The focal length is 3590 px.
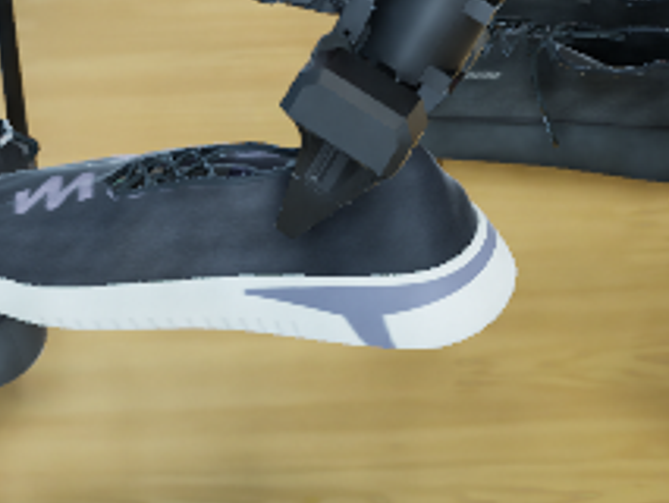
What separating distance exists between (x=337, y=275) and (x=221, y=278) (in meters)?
0.059

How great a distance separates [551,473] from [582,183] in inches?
11.25

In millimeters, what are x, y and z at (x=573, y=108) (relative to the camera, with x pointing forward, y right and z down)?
(2175, 145, -87)

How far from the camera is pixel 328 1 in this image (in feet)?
5.508

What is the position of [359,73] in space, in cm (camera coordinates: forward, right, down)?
(163.6, 1.1, -8.1)

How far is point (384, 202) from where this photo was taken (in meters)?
1.690

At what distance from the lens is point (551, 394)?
2006mm

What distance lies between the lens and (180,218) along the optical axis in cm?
171.8

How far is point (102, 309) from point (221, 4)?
0.667m

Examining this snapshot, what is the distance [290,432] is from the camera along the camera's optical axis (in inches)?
78.31

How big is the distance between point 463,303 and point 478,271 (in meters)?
0.017

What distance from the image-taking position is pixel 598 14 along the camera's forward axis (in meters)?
2.254

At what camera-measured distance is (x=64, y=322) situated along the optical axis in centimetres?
175.0

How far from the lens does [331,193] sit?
1679mm

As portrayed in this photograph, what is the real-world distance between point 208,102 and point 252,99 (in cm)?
2.8

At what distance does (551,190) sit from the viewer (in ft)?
7.140

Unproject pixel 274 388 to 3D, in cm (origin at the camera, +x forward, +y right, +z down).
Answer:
(202.4, -3.4, 7.7)
